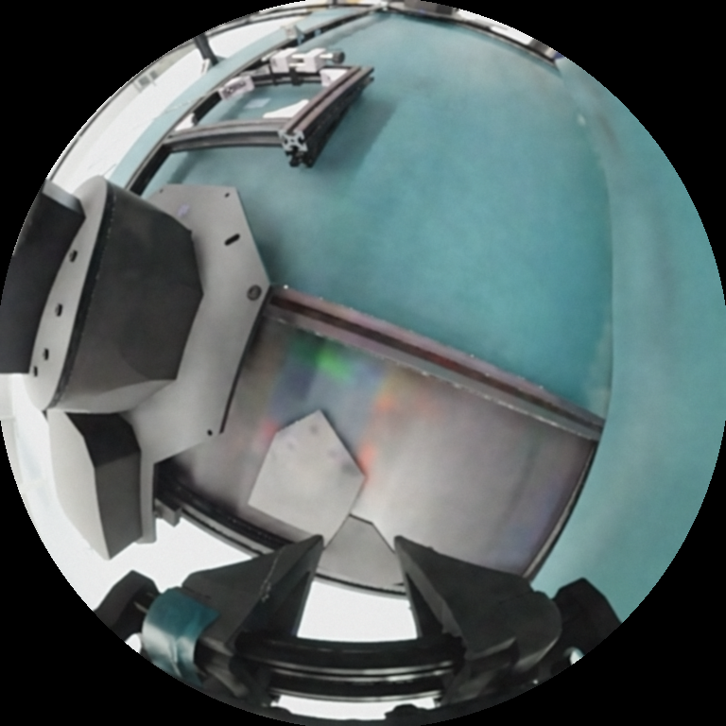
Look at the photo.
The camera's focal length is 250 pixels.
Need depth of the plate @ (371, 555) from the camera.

Approximately 11 cm.

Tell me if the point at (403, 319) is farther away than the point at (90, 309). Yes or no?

Yes.

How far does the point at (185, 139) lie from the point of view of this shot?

Approximately 12 cm.

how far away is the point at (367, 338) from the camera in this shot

Approximately 14 cm.

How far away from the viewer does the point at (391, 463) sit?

Approximately 16 cm.

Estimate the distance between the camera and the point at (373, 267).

Approximately 16 cm.

